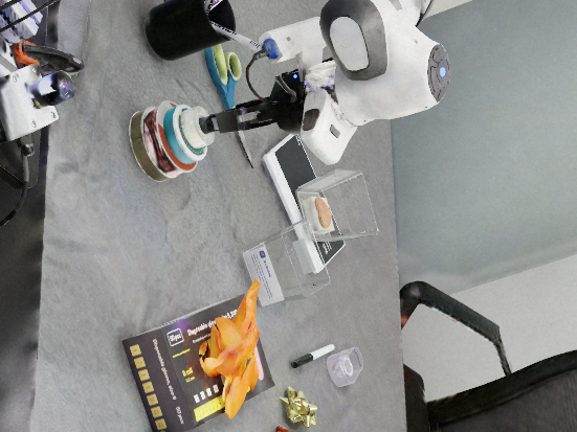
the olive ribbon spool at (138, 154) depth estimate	2.70 m
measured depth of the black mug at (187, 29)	2.79 m
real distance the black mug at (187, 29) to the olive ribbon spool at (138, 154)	0.20 m
